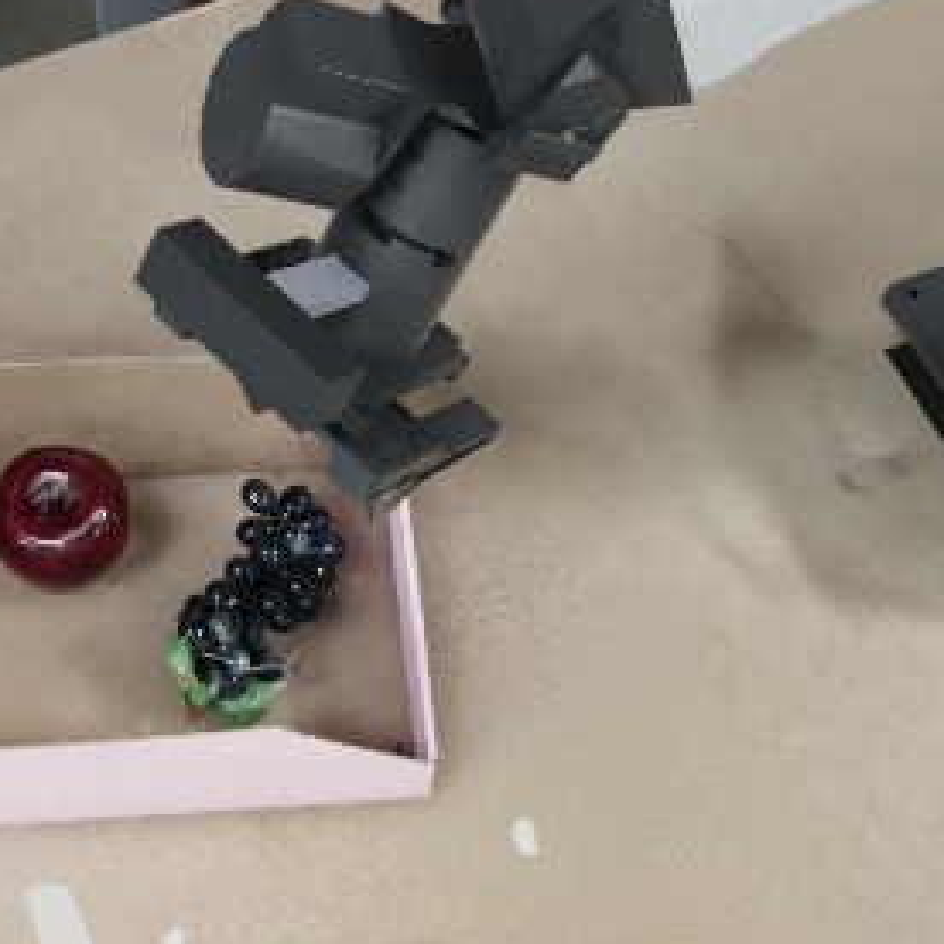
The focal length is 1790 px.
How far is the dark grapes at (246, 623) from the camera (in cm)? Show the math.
Real span ≈ 13.0 cm
Opposite edges: (215, 714), (295, 486)
Apparent span = √((295 − 215)² + (714 − 486)²) = 242 px
Depth = focal length × real span ÷ apparent span = 1790 × 13.0 ÷ 242 = 96.2 cm
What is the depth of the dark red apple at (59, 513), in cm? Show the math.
Real span ≈ 7.9 cm
Opposite edges: (59, 444), (59, 594)
Apparent span = 594 − 444 = 150 px
Depth = focal length × real span ÷ apparent span = 1790 × 7.9 ÷ 150 = 94.3 cm
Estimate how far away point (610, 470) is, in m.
1.034
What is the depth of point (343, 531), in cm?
101.1
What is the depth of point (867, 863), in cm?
91.9
